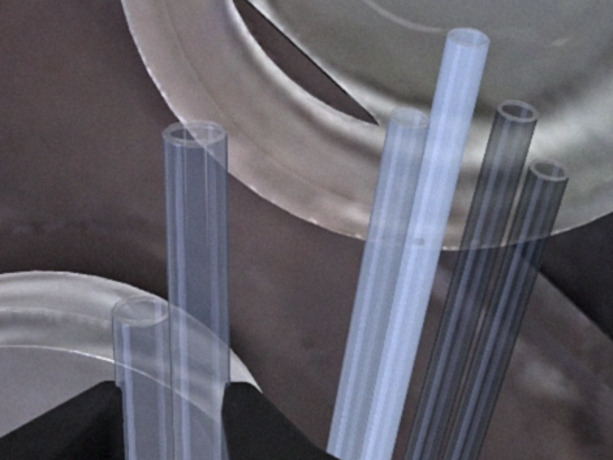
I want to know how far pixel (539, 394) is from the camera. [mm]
242
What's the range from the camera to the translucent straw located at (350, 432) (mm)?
210
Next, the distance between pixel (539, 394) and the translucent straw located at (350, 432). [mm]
50
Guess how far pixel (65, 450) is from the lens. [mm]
93
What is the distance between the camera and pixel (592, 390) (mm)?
232
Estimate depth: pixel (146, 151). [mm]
218
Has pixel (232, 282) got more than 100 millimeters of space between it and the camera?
Yes
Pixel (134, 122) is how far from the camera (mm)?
215
